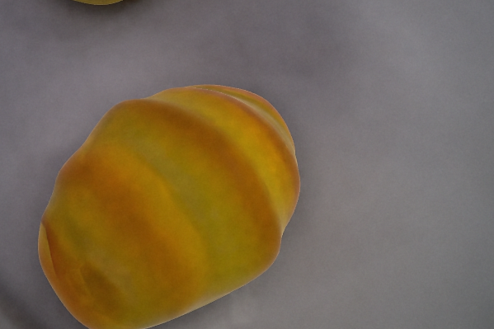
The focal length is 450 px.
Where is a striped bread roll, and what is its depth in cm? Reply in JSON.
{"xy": [167, 190], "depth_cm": 11.4}
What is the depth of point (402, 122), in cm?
18.3
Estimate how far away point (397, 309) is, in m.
0.16
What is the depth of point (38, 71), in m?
0.19
